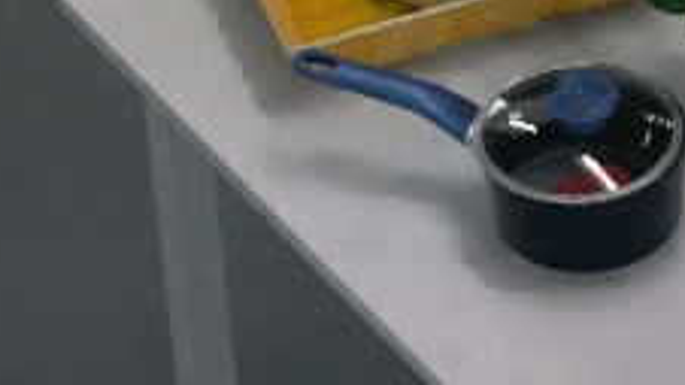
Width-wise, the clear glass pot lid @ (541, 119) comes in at 17 centimeters.
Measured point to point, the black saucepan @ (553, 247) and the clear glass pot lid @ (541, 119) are 10 centimeters apart.
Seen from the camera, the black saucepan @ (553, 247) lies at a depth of 437 centimeters.
